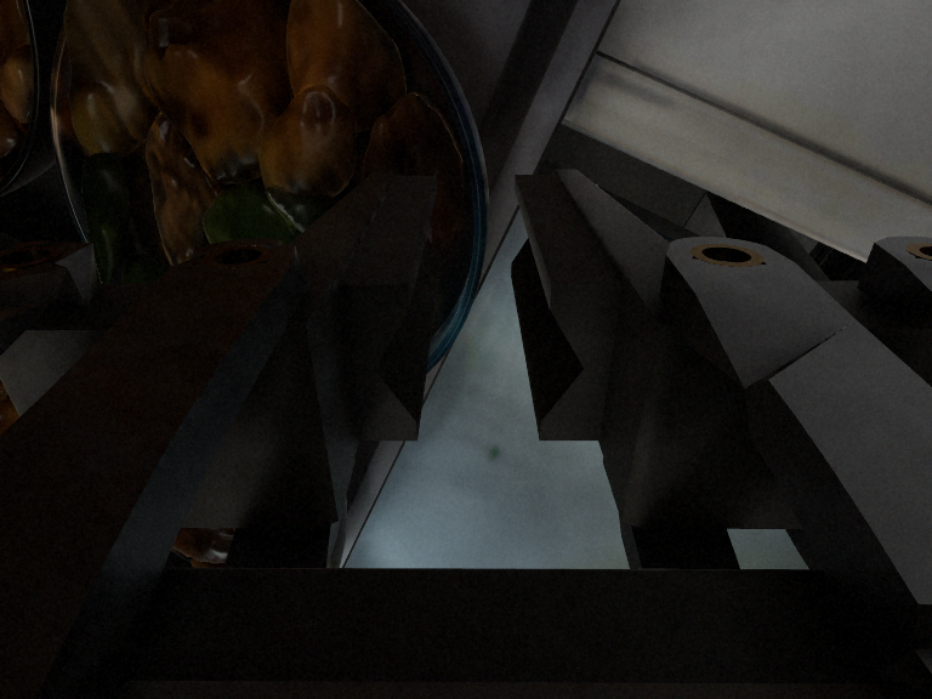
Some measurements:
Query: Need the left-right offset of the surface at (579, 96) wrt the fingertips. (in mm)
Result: right by 28 mm
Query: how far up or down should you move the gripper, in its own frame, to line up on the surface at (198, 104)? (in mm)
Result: up by 22 mm
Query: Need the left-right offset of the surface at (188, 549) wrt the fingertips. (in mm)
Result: left by 100 mm
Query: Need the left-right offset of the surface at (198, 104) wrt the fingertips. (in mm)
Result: left by 56 mm
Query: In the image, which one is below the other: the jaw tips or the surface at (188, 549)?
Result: the surface at (188, 549)
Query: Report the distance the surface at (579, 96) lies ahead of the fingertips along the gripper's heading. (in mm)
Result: about 53 mm
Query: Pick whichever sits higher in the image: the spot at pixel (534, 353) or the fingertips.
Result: the fingertips
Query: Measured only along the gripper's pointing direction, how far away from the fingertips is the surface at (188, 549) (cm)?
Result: about 2.4 cm
